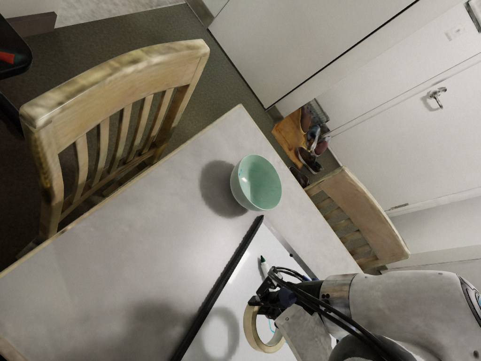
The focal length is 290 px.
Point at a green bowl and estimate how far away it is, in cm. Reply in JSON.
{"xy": [265, 182], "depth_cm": 78.7}
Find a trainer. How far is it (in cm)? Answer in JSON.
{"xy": [304, 154], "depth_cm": 232.7}
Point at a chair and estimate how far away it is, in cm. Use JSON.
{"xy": [138, 79], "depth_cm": 54.1}
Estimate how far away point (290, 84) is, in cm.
206.3
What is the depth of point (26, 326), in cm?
40.6
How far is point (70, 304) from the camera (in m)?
0.447
